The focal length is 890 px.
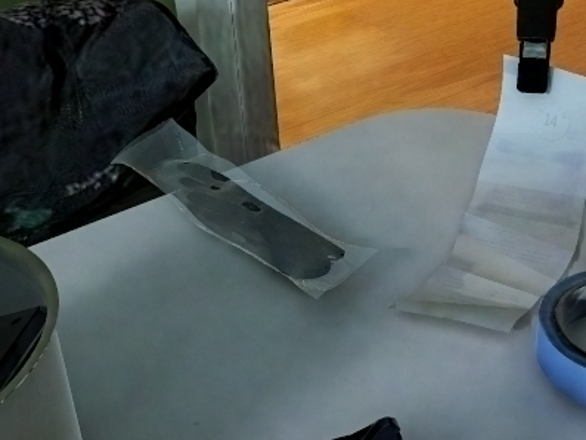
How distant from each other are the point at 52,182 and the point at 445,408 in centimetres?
67.8

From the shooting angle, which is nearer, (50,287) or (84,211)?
(50,287)

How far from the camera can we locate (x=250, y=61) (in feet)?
4.164

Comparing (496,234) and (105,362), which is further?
(496,234)

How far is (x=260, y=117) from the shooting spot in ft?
4.337

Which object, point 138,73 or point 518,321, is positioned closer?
point 518,321

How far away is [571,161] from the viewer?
2.106 ft

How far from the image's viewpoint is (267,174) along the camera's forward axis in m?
0.683

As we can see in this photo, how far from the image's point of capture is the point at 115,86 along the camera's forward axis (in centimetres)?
100.5

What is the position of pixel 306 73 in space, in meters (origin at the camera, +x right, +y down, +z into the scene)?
(0.039, -0.426, 2.565)

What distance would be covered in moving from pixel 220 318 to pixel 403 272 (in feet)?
0.389

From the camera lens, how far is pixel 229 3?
4.006ft

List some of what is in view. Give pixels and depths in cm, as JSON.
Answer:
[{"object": "wrapped black utensil", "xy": [186, 173], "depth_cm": 66.2}, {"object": "white paper strip", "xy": [539, 152], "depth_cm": 65.1}]

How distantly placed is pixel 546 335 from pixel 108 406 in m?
0.233

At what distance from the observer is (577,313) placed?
51.2 centimetres

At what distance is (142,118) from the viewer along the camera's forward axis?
101.8 centimetres

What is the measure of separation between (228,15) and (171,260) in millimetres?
708

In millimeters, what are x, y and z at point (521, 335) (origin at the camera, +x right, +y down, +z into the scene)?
(130, 66, 507)
